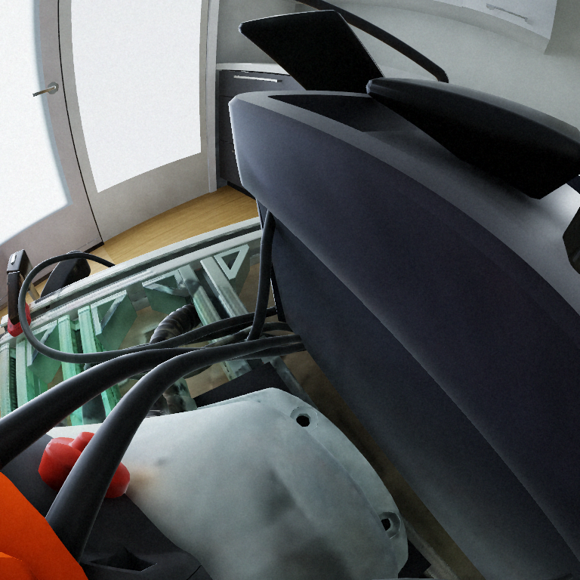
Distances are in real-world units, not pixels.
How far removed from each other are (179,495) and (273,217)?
118mm

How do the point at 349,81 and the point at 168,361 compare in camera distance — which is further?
the point at 349,81

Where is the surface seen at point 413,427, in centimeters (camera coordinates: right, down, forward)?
(5.2, 5.8, 10.3)

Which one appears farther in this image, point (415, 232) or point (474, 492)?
point (474, 492)

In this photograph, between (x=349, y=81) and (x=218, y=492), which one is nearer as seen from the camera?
(x=218, y=492)

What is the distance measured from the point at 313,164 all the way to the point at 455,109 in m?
0.10

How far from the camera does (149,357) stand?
0.07 metres

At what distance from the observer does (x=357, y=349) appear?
0.392 ft

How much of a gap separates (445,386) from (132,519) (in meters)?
0.08

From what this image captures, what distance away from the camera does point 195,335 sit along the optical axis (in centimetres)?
17.0

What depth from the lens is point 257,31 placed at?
0.478 ft

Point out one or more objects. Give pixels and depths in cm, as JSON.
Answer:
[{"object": "thin black slab", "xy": [469, 115], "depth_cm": 10.1}]

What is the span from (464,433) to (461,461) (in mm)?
19

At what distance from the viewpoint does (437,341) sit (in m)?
0.06

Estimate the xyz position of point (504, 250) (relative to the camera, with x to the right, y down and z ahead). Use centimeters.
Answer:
(3.8, -0.7, 4.0)

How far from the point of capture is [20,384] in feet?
0.49

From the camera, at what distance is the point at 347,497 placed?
7.7 centimetres

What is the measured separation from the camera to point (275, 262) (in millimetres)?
169
